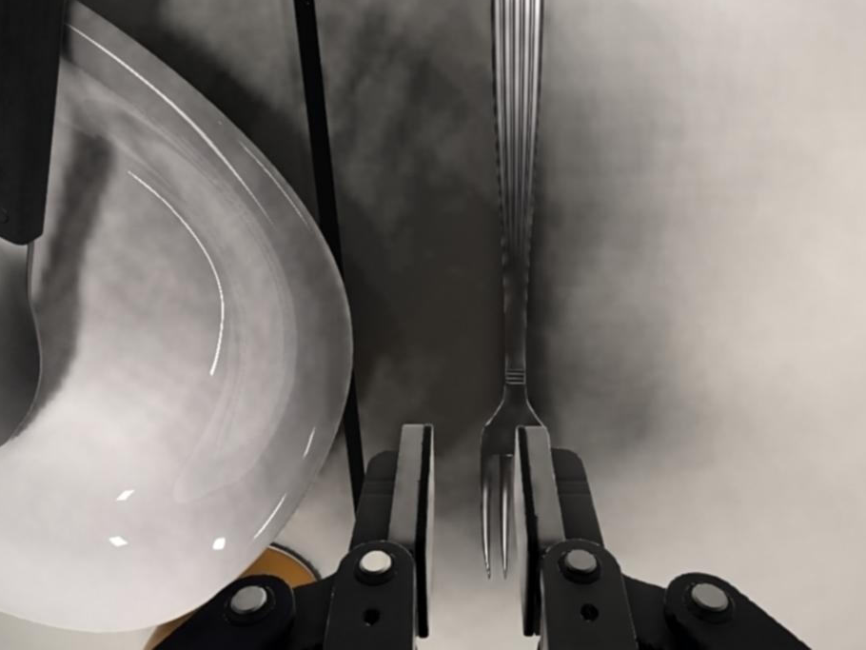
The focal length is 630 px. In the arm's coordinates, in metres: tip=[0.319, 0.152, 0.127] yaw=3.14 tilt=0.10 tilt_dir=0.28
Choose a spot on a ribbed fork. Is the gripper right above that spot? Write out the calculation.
Ribbed fork: pixel (513, 167)
Spot straight below the gripper: (492, 325)
Error right in the picture ≈ 0.006 m
Error up in the picture ≈ 0.052 m
Picture right, in the arm's axes = (cos(yaw), sin(yaw)) = (cos(3.14), sin(3.14)) = (-1.000, 0.002)
Picture up, in the arm's axes = (-sin(yaw), cos(yaw)) = (-0.002, -1.000)
Move = error right × picture right + error up × picture up = 0.006 × (-1.000, 0.002) + 0.052 × (-0.002, -1.000) = (-0.006, -0.052) m
New position = tip + move = (0.319, 0.152) + (-0.006, -0.052) = (0.313, 0.100) m
Distance to move = √((-0.006)² + (-0.052)²) = 0.052 m
Lined up (within 0.02 m)? 0.052 ≥ 0.02, so no
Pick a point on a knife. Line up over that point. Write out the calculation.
Knife: pixel (19, 161)
Spot straight below the gripper: (492, 325)
Error right in the picture ≈ -0.116 m
Error up in the picture ≈ 0.060 m
Picture right, in the arm's axes = (cos(yaw), sin(yaw)) = (cos(3.14), sin(3.14)) = (-1.000, 0.002)
Picture up, in the arm's axes = (-sin(yaw), cos(yaw)) = (-0.002, -1.000)
Move = error right × picture right + error up × picture up = -0.116 × (-1.000, 0.002) + 0.060 × (-0.002, -1.000) = (0.116, -0.060) m
New position = tip + move = (0.319, 0.152) + (0.116, -0.060) = (0.435, 0.092) m
Distance to move = √(0.116² + (-0.060)²) = 0.131 m
Already lined up (within 0.02 m)? 0.131 ≥ 0.02, so no
